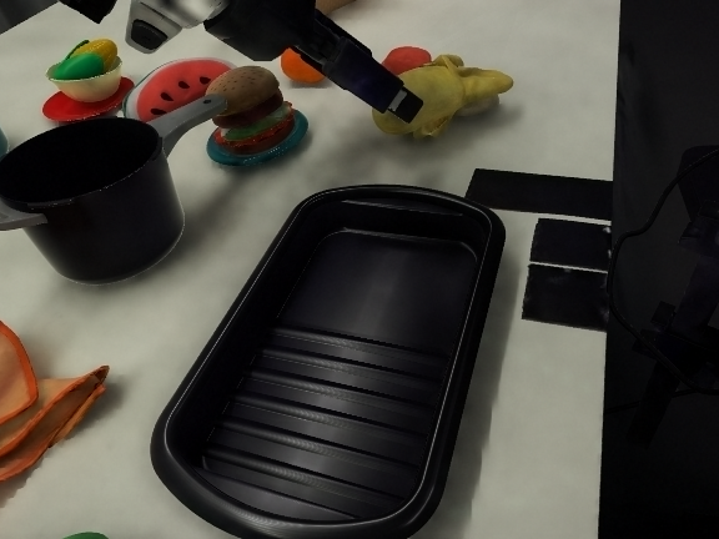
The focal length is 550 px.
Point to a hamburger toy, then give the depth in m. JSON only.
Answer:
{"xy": [254, 109], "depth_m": 0.484}

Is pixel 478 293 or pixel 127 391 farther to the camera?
pixel 127 391

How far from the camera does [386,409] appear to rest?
1.009 ft

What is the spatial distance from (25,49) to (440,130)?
2.246ft

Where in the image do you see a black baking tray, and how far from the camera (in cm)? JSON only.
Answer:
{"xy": [348, 374], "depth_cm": 32.7}

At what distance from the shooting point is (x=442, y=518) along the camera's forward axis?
0.26 metres

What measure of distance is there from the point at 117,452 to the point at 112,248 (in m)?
0.14

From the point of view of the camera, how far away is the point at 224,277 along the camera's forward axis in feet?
1.34

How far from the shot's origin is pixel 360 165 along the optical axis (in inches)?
19.16

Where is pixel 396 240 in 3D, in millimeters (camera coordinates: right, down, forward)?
(27, -22, 407)

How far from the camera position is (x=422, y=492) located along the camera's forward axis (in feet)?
0.80

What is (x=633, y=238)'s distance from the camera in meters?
1.46

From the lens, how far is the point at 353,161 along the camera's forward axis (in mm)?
492

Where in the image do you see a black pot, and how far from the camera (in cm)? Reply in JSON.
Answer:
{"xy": [70, 189], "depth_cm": 45.6}

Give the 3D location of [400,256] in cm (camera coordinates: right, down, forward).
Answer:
(2.9, -0.9, 39.3)

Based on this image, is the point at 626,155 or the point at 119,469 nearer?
the point at 119,469

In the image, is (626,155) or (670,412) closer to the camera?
(670,412)

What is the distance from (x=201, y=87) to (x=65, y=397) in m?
0.36

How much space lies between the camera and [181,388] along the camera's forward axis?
0.30 m

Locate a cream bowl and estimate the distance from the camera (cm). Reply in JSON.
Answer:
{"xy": [88, 91], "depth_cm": 62.2}

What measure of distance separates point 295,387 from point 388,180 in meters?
0.21
